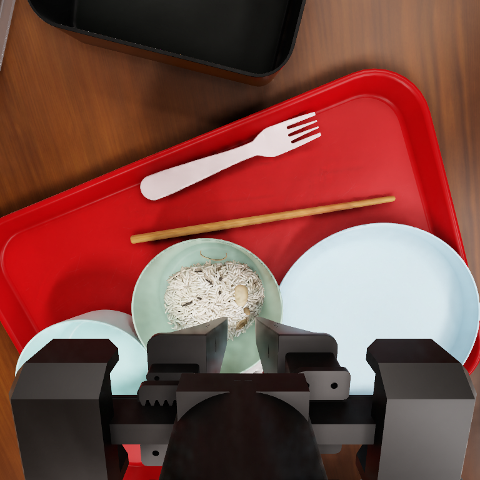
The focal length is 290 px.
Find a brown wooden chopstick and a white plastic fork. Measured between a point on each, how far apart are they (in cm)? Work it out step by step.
Brown wooden chopstick: pixel (185, 232), depth ≈ 25.5 cm
White plastic fork: pixel (190, 174), depth ≈ 24.5 cm
Gap in the image plane ≈ 4.9 cm
Depth gap = 25.5 - 24.5 = 1.0 cm
Distance = √(gap in the image plane² + depth gap²) = √(4.9² + 1.0²) = 5.0 cm
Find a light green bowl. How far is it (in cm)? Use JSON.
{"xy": [147, 299], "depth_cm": 24.4}
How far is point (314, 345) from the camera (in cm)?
13.9
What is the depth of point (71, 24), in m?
0.23
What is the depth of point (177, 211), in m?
0.26
